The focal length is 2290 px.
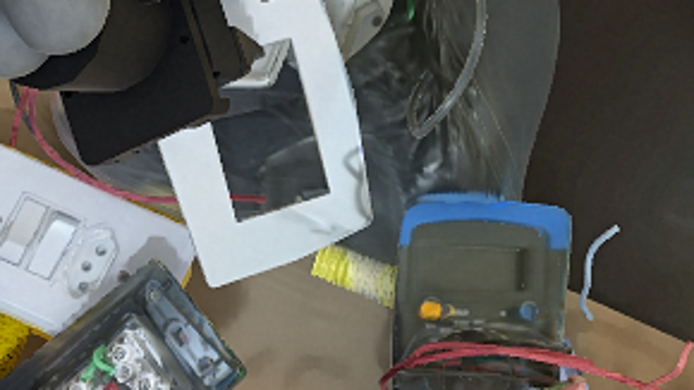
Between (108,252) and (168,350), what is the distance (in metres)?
0.073

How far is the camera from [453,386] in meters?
0.990

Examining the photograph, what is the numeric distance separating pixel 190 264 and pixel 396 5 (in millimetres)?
148

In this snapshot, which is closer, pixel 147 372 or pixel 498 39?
pixel 147 372

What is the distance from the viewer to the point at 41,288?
1.013 m

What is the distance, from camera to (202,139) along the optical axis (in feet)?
3.169

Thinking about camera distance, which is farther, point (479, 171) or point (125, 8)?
point (479, 171)

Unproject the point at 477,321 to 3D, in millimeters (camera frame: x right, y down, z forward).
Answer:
(57, 56, 1008)

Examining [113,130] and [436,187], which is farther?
[436,187]

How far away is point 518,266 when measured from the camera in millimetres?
1017

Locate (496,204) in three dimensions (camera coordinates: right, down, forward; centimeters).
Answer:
(6.7, 0.4, 102.9)

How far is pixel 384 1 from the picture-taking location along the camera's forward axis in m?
1.063

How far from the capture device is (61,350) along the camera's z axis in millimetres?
1001

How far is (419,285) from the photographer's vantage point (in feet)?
3.326

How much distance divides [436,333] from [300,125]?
11.5 cm

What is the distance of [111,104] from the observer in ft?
2.907

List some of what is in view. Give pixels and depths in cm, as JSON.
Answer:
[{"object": "white open frame plate", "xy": [336, 111], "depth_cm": 97.4}]

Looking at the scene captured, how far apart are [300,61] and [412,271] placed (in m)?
0.114
